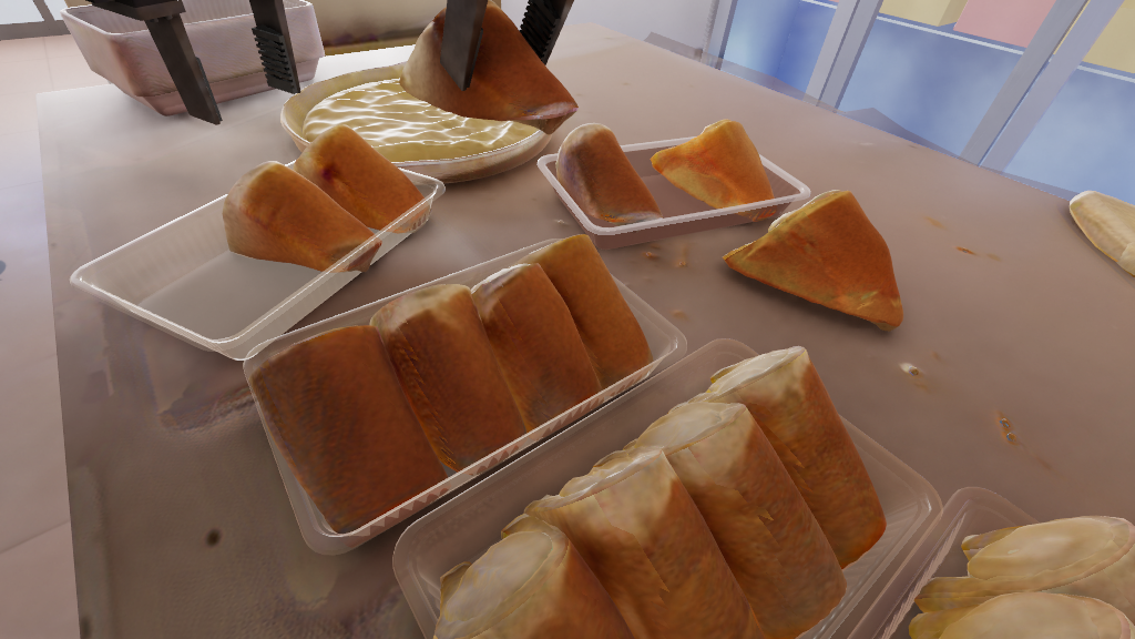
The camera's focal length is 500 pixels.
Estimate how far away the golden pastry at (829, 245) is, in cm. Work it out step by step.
Actual size ≈ 7.8 cm
Endpoints: (808, 300), (851, 191)
Size in the image = √((851 − 808)² + (300 − 191)²) = 117 px
Depth = focal length × actual size ÷ size in the image = 500 × 7.8 ÷ 117 = 33.3 cm
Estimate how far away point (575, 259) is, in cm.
28.6
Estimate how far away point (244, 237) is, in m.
0.347
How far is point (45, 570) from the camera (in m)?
1.021
